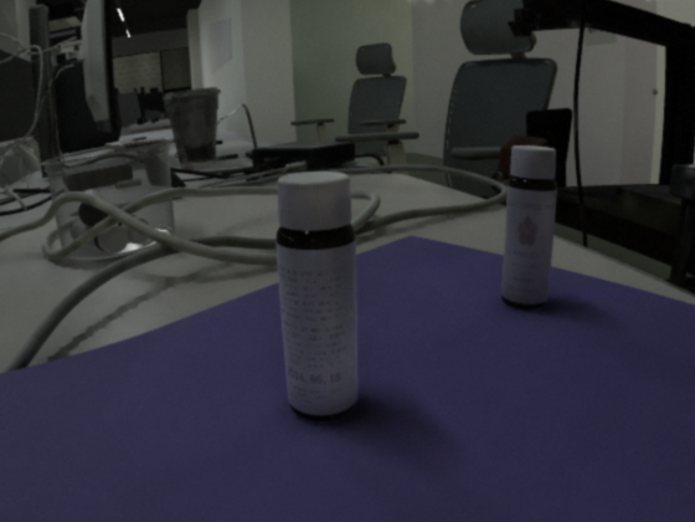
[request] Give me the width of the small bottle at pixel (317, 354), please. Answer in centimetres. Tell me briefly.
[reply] 2.3 cm or so.
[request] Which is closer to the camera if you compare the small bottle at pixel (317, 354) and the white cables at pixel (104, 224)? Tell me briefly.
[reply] Pretty sure it's the small bottle.
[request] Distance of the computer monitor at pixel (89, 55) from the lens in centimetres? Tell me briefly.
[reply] The camera is 90.4 cm from the computer monitor at pixel (89, 55).
